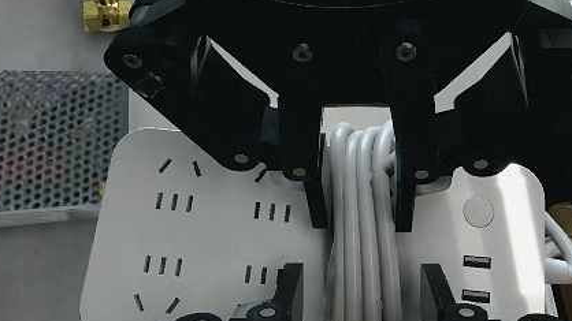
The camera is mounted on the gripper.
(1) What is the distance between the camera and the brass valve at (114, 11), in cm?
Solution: 39.7 centimeters
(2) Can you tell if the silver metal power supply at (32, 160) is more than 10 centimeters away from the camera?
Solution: Yes
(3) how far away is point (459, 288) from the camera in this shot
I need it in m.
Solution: 0.205 meters
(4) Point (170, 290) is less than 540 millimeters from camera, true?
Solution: Yes
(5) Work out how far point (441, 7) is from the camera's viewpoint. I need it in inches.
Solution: 4.5 inches
